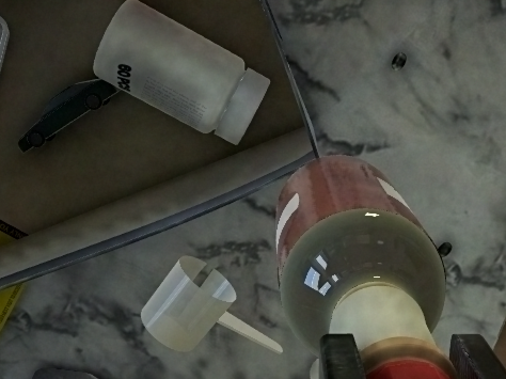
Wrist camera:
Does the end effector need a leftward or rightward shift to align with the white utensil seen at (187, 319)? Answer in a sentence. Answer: Compared with the jaws, the white utensil is off to the left.
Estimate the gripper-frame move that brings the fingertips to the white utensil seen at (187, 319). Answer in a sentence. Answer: Using the gripper's own axes, the move from the fingertips to the white utensil seen at (187, 319) is 82 millimetres left, 111 millimetres down and 306 millimetres forward.
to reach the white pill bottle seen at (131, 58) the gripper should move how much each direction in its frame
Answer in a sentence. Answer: The arm brings its fingertips to the white pill bottle seen at (131, 58) by translating the gripper 104 millimetres left, 53 millimetres up and 296 millimetres forward.
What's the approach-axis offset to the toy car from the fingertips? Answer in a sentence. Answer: In the gripper's forward direction, the gap from the tips to the toy car measures 321 millimetres.
